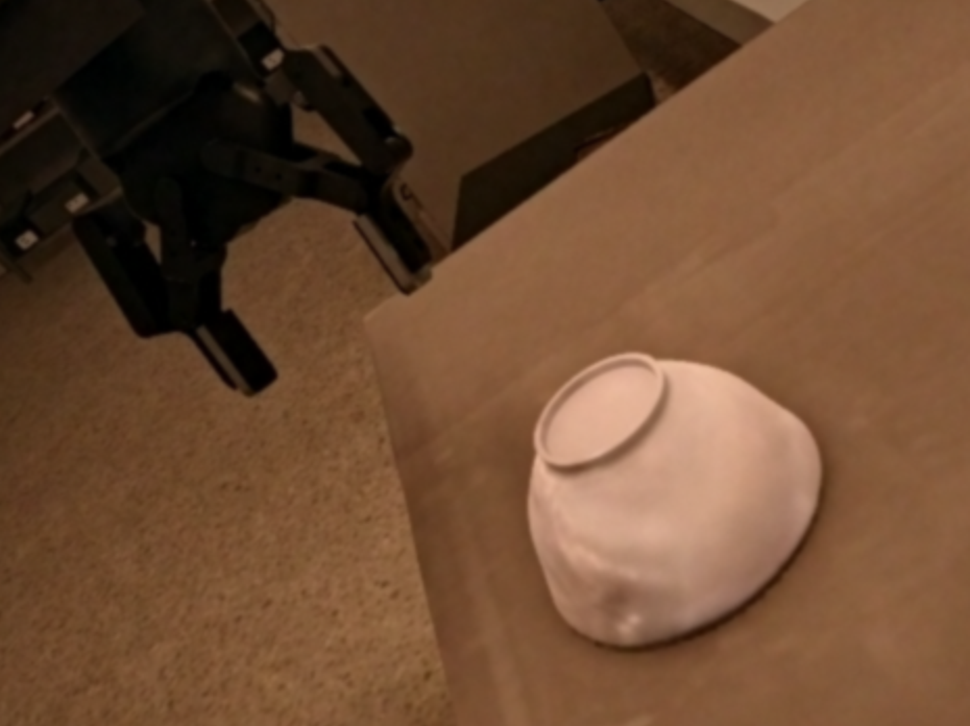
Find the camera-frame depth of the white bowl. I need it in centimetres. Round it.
~45 cm
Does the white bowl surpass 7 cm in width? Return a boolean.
true
